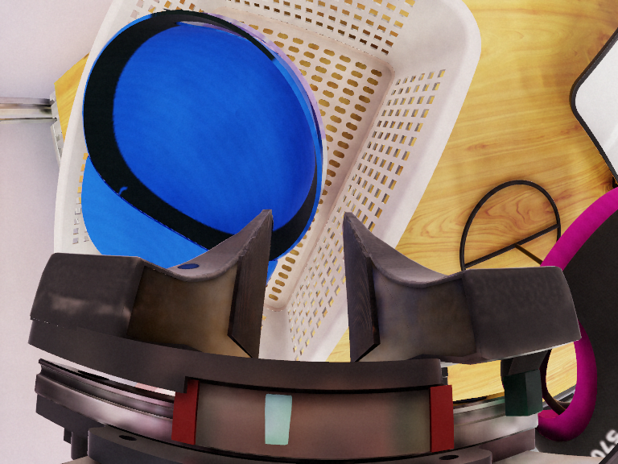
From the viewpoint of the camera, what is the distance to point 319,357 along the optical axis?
0.674ft

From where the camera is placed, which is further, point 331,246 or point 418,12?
point 331,246

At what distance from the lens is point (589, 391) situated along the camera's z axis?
0.072m

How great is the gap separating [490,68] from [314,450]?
334 mm

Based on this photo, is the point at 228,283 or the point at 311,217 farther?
the point at 311,217

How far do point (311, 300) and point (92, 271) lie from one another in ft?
0.730

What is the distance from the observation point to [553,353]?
1.022ft

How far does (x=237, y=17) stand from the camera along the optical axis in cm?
23.4

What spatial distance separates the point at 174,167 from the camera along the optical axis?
0.816 ft

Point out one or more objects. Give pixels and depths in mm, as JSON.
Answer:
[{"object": "black wire hat stand", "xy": [465, 232], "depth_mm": 273}, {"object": "white plastic basket", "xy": [426, 29], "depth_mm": 166}]

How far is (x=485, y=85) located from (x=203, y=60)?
0.866 ft

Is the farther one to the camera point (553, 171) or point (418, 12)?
point (553, 171)

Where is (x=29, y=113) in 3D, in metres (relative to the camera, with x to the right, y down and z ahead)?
(-0.402, -0.169, 0.262)

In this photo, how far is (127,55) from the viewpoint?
0.145 metres

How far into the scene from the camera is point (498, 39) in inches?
8.55

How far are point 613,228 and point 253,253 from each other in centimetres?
16.1

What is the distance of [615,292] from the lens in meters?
0.071

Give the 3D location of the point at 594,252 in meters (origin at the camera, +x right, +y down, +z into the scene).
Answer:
(0.128, 0.009, 0.088)
